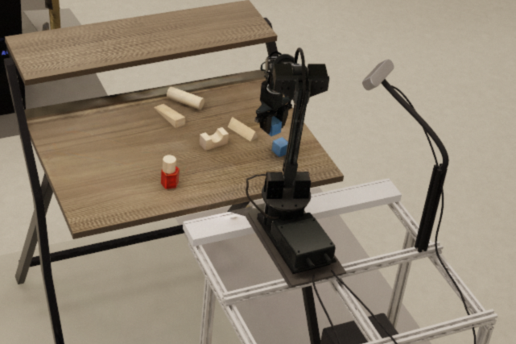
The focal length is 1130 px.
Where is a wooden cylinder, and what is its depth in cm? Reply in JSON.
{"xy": [183, 96], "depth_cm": 271.6}
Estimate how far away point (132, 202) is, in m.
2.438
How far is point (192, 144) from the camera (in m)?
2.612
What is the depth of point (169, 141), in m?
2.616
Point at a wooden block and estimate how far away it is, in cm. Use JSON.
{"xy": [223, 135], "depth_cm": 259.9}
